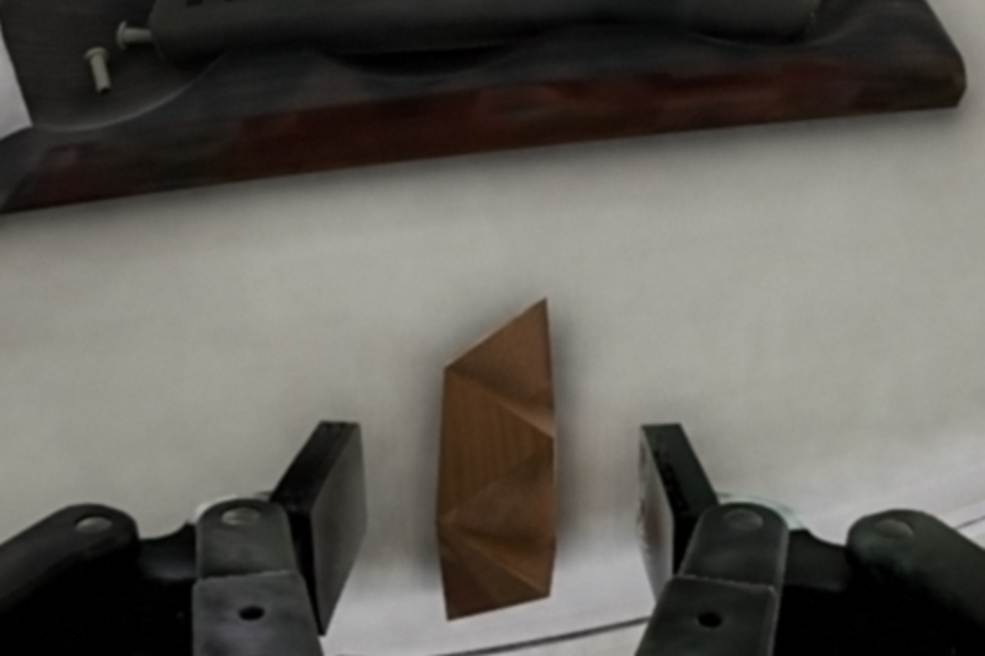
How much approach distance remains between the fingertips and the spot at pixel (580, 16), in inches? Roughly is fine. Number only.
3
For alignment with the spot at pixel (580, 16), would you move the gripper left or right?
right
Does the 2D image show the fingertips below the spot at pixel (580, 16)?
yes
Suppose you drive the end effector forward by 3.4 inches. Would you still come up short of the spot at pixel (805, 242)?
no
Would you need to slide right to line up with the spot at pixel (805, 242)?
yes
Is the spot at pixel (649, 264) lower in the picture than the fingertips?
no
